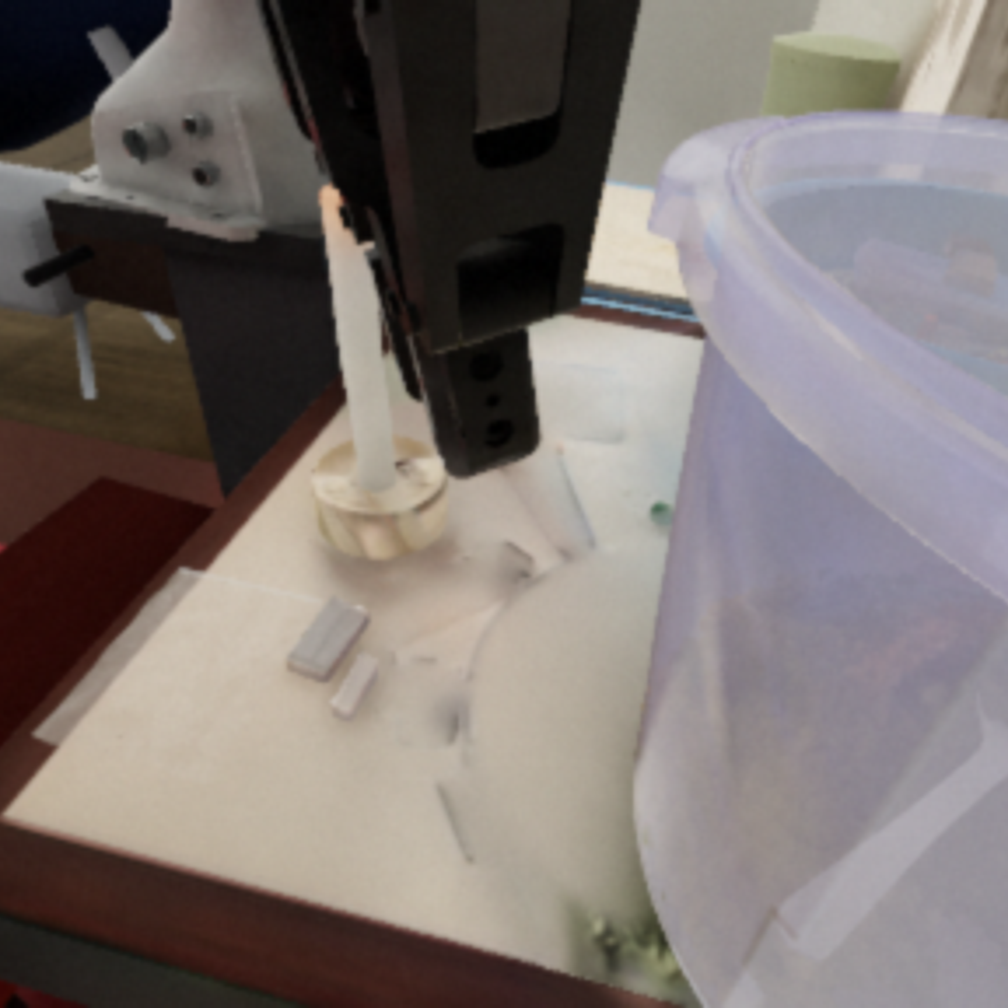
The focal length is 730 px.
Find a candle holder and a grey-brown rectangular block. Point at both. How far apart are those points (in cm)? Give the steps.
Candle holder: pixel (358, 502), depth ≈ 28.7 cm
Grey-brown rectangular block: pixel (323, 659), depth ≈ 24.7 cm
Gap across the image ≈ 5.4 cm
Depth gap = 28.7 − 24.7 = 4.0 cm
Straight-line distance = √(gap across the image² + depth gap²) = √(5.4² + 4.0²) = 6.7 cm
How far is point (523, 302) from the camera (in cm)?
10.6
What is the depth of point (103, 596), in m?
0.535
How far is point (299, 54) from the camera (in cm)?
9.6
